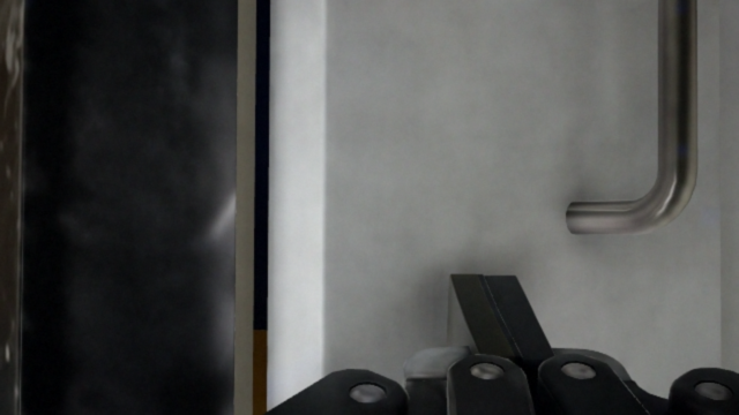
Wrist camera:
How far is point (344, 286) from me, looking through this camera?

157 mm

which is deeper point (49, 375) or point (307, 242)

point (307, 242)

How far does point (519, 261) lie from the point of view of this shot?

191 mm

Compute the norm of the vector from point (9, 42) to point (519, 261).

116 mm

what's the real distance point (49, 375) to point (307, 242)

51 mm

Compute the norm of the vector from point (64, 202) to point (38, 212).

4 mm

